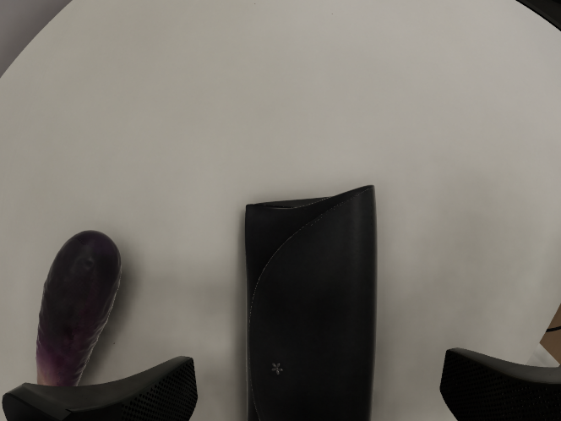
How much should the claw move across and up or down to aim at pixel <398, 411>?
=> 5.3 cm right, then 6.2 cm down.
aligned with the black case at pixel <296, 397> within 1 cm? Return a boolean.
=> False
Find the gripper-frame vertical offset from the pointing axis to the purple eggplant.
=> 1.5 cm down.
Determine whether the purple eggplant is positioned to the right of the gripper in the frame. Return a boolean.
=> False
